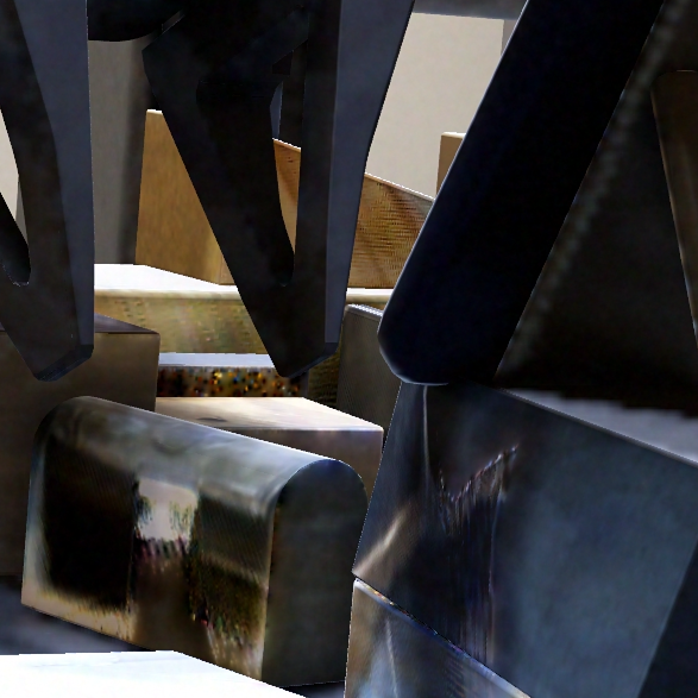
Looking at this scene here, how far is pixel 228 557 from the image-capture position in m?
0.482

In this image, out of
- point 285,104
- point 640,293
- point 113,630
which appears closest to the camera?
point 640,293

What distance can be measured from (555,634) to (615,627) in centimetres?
1.4

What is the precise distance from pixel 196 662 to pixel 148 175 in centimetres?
28.0

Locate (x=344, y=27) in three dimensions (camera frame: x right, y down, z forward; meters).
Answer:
(-0.001, -0.053, 0.514)

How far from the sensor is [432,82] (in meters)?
1.955

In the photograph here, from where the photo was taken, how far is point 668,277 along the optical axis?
1.436ft

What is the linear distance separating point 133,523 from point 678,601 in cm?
14.8

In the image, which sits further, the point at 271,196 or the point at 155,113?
the point at 155,113

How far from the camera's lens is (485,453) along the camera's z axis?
1.404ft

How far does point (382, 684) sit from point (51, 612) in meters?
0.085

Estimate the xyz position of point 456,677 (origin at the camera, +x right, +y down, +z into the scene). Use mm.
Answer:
(15, 45, 422)

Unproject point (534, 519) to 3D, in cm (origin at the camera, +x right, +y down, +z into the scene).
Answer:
(2.5, 2.3, 40.9)

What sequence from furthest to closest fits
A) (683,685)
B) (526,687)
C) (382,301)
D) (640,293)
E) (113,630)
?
(382,301), (113,630), (640,293), (526,687), (683,685)

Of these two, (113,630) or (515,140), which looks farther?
(113,630)

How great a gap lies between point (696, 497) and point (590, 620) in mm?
23

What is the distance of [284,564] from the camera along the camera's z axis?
18.77 inches

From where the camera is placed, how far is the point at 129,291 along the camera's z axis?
63.3 cm

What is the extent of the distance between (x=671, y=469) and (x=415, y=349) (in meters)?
0.065

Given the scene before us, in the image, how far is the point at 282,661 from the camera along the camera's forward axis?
18.87 inches

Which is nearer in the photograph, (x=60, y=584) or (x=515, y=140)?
(x=515, y=140)

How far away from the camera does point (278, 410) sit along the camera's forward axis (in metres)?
0.583

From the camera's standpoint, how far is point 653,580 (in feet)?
1.236
